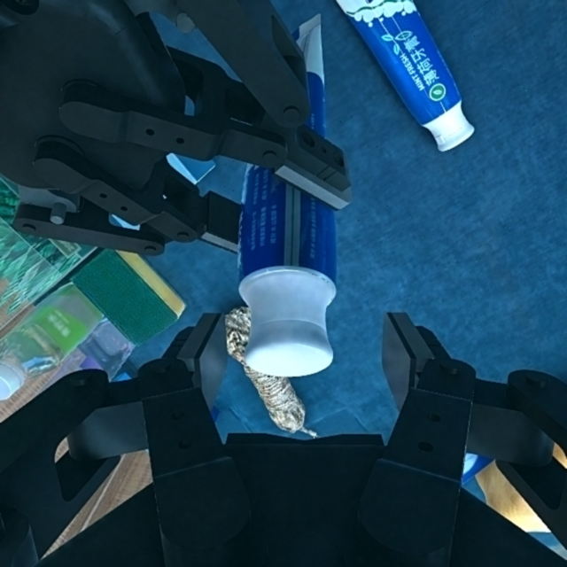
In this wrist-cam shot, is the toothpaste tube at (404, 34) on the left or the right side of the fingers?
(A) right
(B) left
A
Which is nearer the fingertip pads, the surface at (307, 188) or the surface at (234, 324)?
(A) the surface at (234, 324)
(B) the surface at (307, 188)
B
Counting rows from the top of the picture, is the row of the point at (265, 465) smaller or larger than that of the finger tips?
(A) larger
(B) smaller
A
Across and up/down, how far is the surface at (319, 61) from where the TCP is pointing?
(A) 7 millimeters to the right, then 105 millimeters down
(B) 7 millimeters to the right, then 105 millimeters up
B
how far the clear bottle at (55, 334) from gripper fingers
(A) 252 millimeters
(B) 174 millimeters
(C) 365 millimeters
C
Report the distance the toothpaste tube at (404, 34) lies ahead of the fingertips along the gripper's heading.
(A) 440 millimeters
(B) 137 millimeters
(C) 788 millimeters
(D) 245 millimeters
D
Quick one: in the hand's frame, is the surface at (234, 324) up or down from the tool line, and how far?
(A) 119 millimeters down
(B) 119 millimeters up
A
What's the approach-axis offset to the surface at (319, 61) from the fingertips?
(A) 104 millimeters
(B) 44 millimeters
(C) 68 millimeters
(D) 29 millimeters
A
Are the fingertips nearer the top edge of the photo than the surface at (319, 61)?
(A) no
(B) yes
A
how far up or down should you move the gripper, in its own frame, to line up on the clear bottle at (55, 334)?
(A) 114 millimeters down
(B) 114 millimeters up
A
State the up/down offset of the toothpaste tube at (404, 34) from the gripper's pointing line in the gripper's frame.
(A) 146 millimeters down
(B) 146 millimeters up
B
